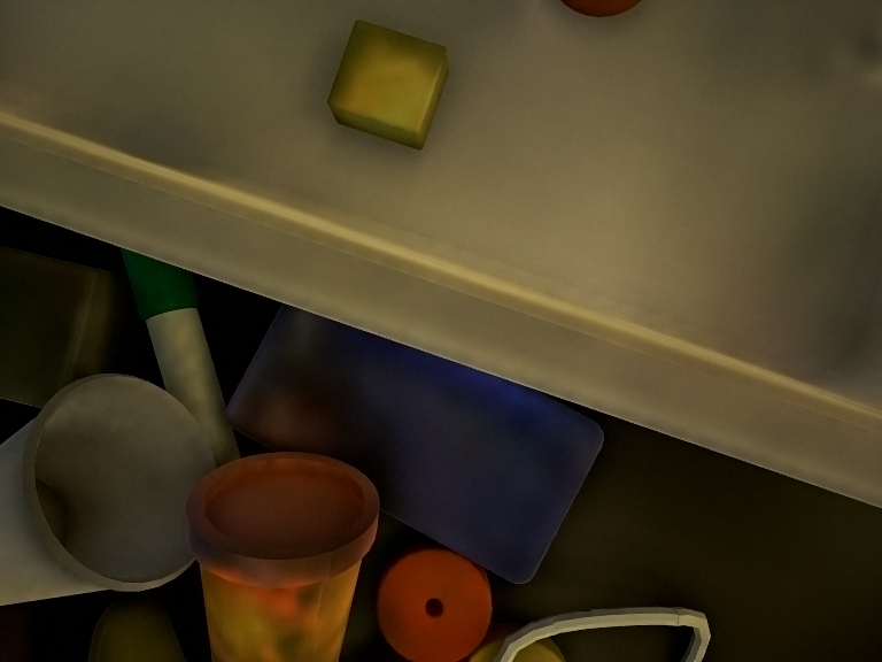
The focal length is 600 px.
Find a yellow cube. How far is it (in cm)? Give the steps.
Position in the image: (368, 81)
Opposite edges: (339, 67), (439, 101)
Span in the image = sqrt((439 - 339)^2 + (101 - 67)^2) = 106 px
Real span ≈ 3.3 cm
Distance from the camera = focal length * real span / span in the image = 600 * 3.3 / 106 = 18.7 cm
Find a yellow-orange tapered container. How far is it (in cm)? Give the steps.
Position in the image: (278, 515)
Opposite edges: (194, 556), (364, 556)
Span in the image = 364 - 194 = 170 px
Real span ≈ 4.0 cm
Distance from the camera = focal length * real span / span in the image = 600 * 4.0 / 170 = 14.1 cm
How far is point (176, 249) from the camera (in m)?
0.10
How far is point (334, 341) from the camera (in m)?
0.18
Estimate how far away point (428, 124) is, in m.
0.19
